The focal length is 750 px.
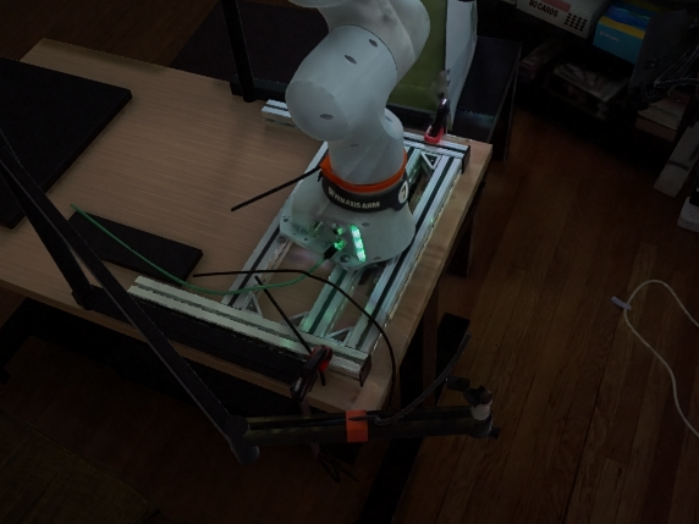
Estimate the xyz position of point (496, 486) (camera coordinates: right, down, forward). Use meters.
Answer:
(0.343, 0.524, 1.735)

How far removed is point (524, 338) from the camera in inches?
77.70

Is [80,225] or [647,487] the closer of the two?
[80,225]

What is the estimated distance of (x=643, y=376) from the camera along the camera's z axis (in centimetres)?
188.5

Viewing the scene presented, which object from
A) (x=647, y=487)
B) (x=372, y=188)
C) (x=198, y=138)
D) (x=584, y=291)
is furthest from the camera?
(x=584, y=291)

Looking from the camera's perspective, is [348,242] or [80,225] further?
[80,225]

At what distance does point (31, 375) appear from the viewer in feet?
6.557

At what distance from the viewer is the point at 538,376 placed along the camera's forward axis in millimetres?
1903

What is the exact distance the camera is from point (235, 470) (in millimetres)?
1798

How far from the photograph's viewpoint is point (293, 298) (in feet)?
4.024

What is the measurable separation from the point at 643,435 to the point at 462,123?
2.843ft

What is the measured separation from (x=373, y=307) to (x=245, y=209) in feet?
1.136

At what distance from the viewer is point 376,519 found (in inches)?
62.31

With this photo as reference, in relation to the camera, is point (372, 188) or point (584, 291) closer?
point (372, 188)

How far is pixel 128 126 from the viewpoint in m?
1.528

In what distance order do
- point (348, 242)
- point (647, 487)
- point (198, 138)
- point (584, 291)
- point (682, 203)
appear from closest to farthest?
point (348, 242)
point (198, 138)
point (647, 487)
point (584, 291)
point (682, 203)

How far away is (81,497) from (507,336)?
3.758ft

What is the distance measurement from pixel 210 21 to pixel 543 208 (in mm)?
1124

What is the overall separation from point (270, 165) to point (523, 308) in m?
0.924

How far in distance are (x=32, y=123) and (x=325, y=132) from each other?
87.1 cm

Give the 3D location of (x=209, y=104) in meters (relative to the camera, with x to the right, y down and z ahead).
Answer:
(-0.291, -0.328, 1.552)

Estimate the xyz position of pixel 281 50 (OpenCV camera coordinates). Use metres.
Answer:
(-0.187, -0.584, 2.064)

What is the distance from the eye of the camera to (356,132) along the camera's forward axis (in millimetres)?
947
